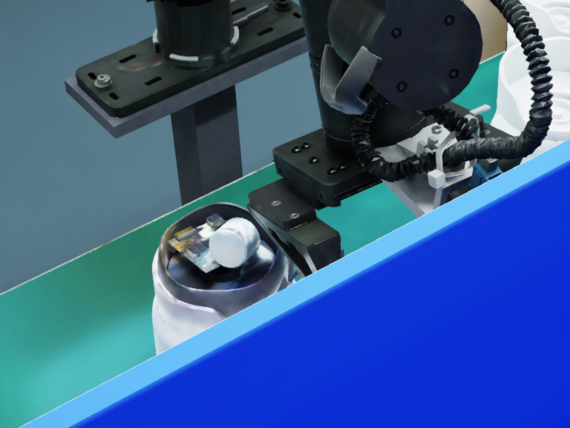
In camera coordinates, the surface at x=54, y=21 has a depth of 2635 millimetres.
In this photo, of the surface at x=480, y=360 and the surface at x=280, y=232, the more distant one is the surface at x=280, y=232.
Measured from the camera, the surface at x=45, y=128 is 2393 millimetres away.
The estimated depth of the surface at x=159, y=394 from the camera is 404 millimetres.
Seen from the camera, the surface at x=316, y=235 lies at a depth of 755 millimetres.
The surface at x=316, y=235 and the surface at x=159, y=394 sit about 357 millimetres from each other.
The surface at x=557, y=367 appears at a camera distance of 527 millimetres.
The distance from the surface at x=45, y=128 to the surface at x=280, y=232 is 1673 millimetres.
